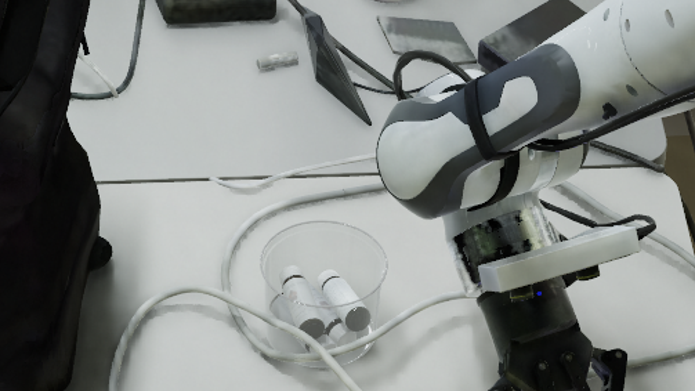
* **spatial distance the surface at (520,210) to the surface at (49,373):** 0.4 m
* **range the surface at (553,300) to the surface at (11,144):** 0.5 m
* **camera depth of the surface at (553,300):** 3.0 m
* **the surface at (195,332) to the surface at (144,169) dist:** 0.2 m
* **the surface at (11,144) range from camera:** 2.9 m
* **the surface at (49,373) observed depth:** 3.1 m
